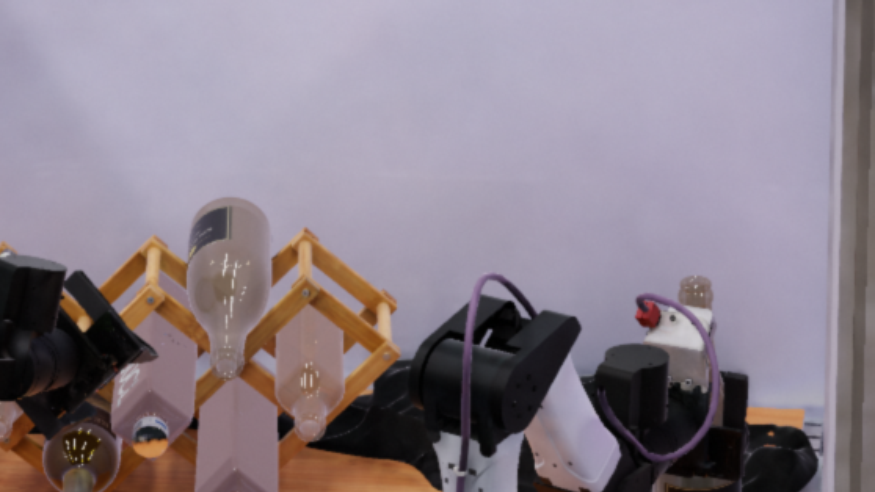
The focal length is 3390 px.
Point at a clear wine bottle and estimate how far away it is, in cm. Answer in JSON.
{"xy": [234, 276], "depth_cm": 326.2}
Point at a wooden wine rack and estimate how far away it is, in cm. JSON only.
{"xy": [364, 329], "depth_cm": 331.3}
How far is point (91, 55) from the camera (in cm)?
354.0
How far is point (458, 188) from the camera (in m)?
3.528
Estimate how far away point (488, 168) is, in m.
3.512
